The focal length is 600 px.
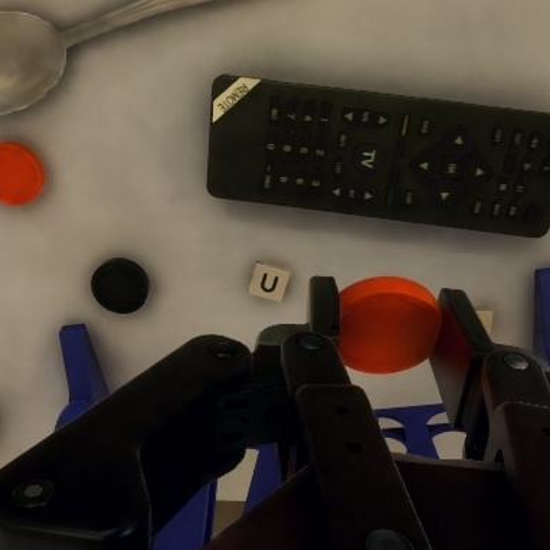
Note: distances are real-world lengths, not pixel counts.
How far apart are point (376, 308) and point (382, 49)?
16.3 cm

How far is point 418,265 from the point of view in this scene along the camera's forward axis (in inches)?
12.57

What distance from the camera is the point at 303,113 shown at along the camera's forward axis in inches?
10.44

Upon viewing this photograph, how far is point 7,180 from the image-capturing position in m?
0.309

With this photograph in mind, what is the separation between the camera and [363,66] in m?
0.281

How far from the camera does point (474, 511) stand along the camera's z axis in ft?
0.287

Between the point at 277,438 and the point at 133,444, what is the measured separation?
0.135ft

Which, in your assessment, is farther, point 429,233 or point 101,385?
point 101,385

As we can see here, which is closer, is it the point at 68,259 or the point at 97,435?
the point at 97,435

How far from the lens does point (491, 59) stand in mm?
276

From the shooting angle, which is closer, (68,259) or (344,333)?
(344,333)

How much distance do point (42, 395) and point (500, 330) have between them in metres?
0.275

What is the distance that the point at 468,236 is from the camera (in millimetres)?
311

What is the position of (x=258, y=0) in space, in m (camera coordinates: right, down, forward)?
(-0.007, -0.121, 0.273)

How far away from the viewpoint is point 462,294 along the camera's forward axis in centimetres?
16.2

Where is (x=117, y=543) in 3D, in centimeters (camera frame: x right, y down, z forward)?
(-2.0, 3.5, 7.7)

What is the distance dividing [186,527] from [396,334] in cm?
14.0

